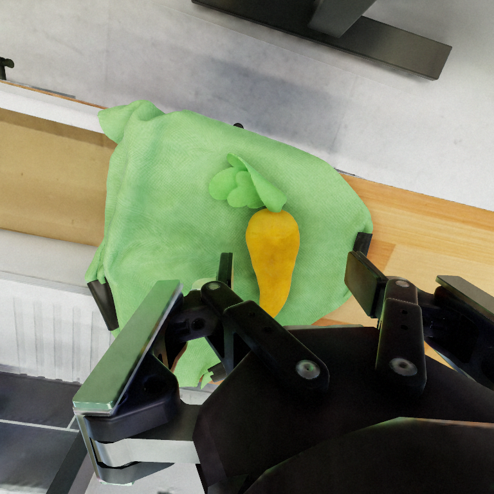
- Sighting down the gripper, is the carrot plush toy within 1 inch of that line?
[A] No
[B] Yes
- B
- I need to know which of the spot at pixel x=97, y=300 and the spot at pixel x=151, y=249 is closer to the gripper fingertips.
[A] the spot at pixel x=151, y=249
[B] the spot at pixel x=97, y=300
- A
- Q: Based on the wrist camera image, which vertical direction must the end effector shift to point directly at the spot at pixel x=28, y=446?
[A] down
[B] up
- A
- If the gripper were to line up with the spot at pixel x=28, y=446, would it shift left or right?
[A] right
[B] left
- B
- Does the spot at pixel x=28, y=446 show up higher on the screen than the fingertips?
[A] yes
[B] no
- B
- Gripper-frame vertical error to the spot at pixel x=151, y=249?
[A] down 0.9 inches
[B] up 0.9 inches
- A
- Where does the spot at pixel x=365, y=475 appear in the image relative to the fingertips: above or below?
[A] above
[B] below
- B
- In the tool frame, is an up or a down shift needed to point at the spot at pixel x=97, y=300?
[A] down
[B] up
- A
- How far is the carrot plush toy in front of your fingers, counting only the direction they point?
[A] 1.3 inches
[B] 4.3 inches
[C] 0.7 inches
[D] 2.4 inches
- A
